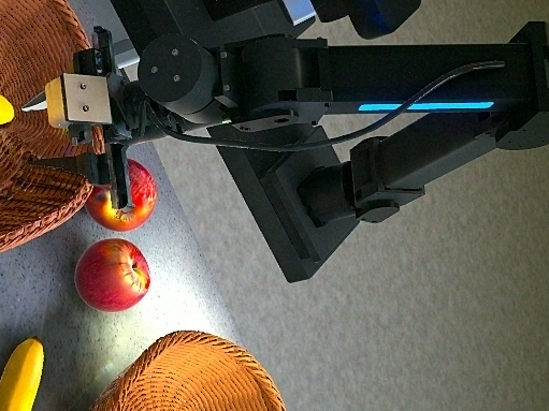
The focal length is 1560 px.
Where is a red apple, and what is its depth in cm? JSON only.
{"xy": [121, 279], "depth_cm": 157.3}
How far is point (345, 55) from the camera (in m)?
1.365
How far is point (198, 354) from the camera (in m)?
1.658
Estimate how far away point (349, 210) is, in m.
1.742
